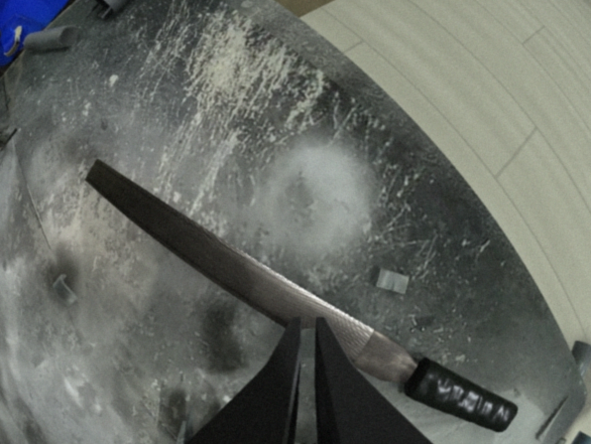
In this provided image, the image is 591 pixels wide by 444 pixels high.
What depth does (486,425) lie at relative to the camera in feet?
0.427

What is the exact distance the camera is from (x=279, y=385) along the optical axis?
0.061 metres

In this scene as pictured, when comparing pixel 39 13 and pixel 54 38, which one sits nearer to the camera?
pixel 54 38

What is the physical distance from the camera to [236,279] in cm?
15.7

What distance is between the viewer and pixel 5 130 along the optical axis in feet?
0.579

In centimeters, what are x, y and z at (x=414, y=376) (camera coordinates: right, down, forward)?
(6.5, 8.4, 14.1)

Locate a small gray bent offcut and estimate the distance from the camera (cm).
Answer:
(64,292), 15.5 cm

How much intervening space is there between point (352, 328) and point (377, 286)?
2.6 cm

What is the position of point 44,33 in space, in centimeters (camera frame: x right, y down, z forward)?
(-23.8, -18.0, 17.5)

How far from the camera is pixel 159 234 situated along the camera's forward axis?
0.532 ft

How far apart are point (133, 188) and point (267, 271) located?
0.320ft

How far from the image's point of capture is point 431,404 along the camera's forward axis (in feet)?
0.439

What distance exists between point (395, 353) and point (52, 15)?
0.682m

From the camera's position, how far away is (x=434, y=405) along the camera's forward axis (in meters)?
0.134

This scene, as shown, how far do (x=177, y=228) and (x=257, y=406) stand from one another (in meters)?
0.129

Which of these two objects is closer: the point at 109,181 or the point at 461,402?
the point at 461,402

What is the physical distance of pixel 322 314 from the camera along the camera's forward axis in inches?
6.04

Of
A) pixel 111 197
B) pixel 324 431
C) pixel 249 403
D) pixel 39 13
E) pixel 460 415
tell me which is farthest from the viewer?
pixel 39 13
